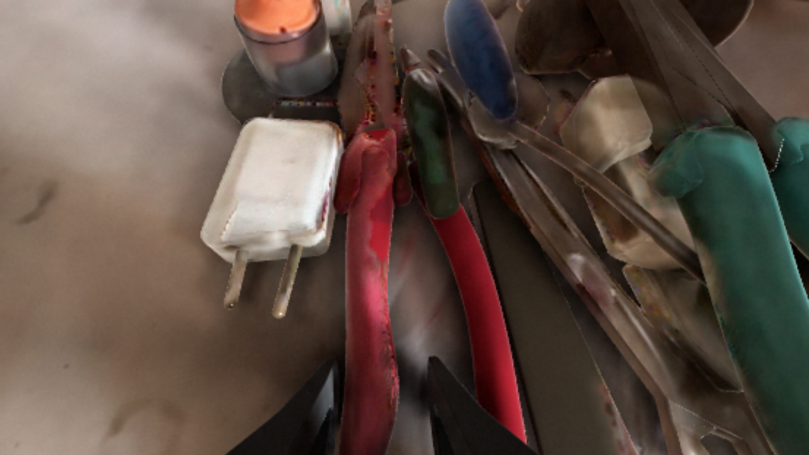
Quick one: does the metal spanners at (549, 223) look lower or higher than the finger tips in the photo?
higher

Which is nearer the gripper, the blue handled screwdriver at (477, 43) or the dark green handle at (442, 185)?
dark green handle

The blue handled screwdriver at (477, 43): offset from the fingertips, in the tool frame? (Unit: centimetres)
4.0 right, 10.6 up, 8.1 forward

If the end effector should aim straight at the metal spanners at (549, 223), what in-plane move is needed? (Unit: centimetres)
6.3 right, 4.1 up

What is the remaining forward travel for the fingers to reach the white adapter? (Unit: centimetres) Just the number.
3.5

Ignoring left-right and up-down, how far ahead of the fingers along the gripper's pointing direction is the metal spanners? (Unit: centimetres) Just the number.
3.4

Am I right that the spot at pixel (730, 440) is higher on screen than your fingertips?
no

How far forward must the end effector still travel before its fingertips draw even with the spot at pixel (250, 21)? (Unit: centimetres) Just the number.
6.8

